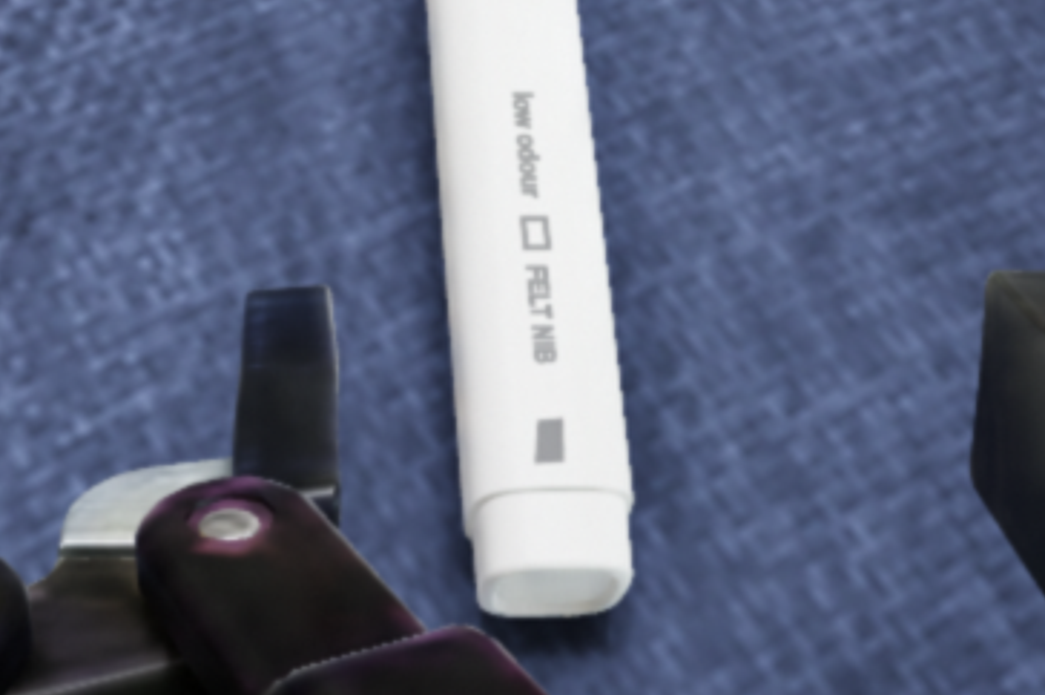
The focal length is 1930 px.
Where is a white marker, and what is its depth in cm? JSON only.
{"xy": [538, 521], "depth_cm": 19.0}
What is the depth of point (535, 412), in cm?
19.5
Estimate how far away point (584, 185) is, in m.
0.21
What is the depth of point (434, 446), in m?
0.21
